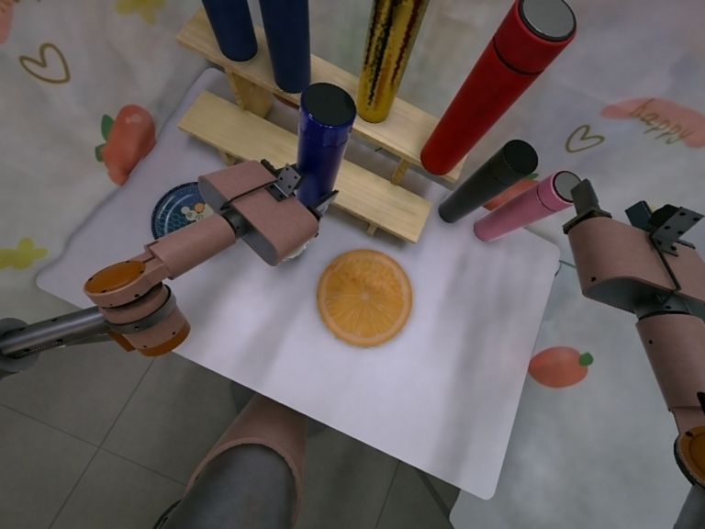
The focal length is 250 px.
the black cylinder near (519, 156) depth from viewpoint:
41 centimeters.
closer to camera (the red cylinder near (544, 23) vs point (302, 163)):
The red cylinder near (544, 23).
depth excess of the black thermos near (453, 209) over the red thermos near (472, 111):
26 centimeters.
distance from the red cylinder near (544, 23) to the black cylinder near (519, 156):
21 centimeters.
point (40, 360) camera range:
107 centimeters.
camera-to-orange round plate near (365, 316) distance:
55 centimeters.
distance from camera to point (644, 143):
40 centimeters.
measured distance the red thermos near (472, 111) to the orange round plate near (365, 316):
40 centimeters.
